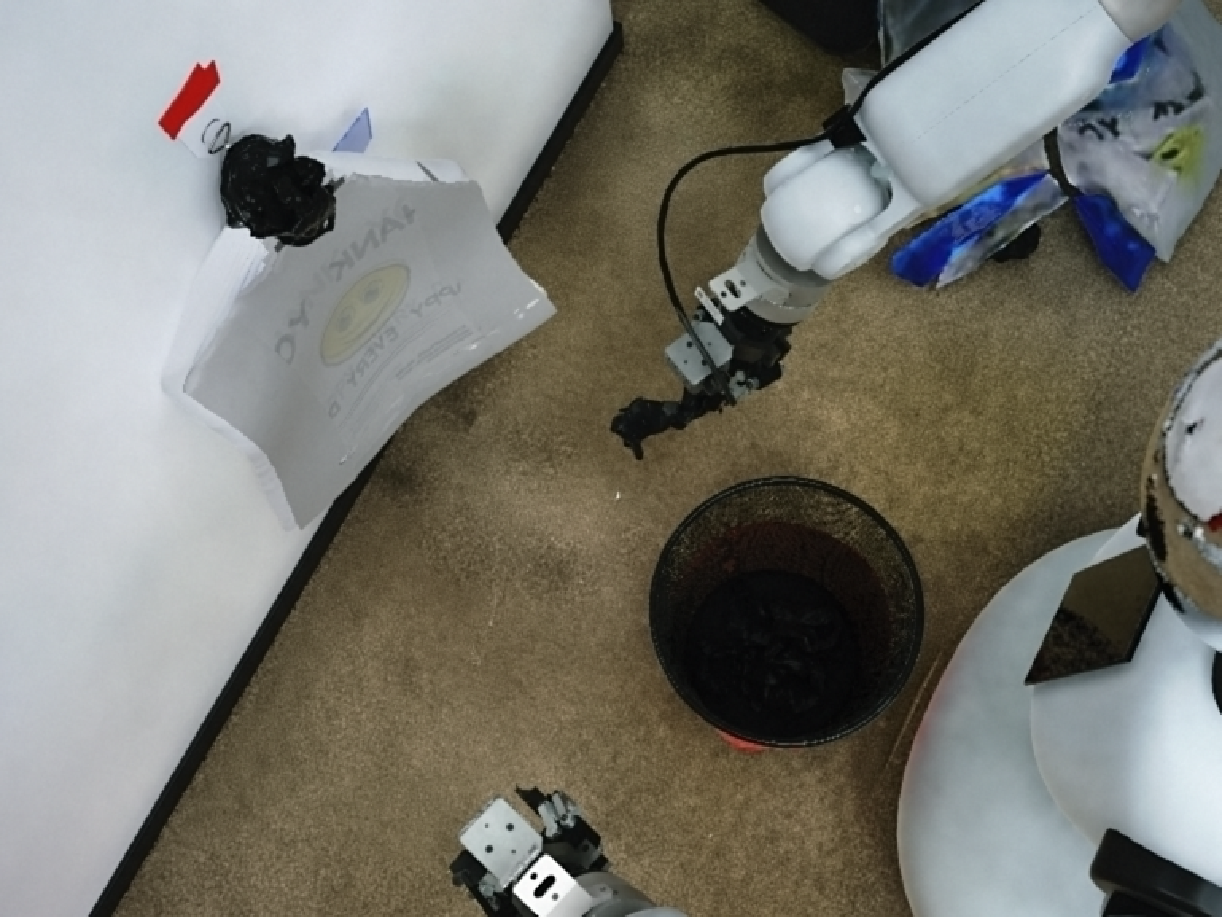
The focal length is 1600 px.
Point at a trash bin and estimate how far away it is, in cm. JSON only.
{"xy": [739, 558], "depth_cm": 158.7}
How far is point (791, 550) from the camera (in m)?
1.58
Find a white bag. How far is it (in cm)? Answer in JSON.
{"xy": [355, 343], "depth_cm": 137.8}
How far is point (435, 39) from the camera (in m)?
1.38
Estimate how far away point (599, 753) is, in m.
1.62
